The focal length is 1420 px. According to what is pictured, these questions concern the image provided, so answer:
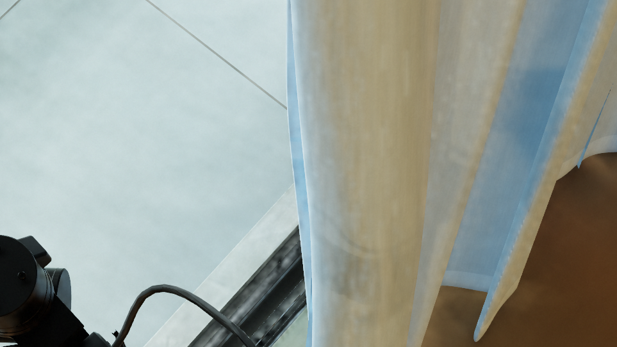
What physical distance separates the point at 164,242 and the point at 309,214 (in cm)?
121.2

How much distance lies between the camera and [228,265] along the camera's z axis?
7.267ft

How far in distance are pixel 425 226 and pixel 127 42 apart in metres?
1.042

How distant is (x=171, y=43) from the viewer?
7.788ft

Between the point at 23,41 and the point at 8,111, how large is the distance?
0.130 metres

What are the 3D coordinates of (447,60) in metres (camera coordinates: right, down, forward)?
(0.107, -0.087, 1.091)

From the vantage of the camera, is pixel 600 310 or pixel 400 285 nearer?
pixel 400 285

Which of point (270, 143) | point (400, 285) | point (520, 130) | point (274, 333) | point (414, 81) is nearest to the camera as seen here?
point (414, 81)

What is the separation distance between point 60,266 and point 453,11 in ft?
4.388

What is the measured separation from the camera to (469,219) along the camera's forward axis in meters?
1.897

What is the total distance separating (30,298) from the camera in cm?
94.2

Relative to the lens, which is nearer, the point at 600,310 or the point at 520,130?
the point at 520,130

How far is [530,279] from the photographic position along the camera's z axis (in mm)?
2199

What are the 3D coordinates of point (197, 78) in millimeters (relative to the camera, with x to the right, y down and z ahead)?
(-185, -158, 2349)

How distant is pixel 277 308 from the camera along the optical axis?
2.159 metres

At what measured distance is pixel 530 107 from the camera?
61.68 inches

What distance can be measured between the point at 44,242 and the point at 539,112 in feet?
3.168

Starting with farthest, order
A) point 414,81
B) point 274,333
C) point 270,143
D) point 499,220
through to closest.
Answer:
1. point 270,143
2. point 274,333
3. point 499,220
4. point 414,81

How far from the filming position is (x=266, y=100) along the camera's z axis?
2332 millimetres

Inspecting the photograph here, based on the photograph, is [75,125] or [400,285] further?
[75,125]

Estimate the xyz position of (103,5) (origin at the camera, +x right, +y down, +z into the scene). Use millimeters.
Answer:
(-348, -285, 2402)

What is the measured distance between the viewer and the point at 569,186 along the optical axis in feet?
7.398

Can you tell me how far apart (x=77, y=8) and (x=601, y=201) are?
92.8 cm
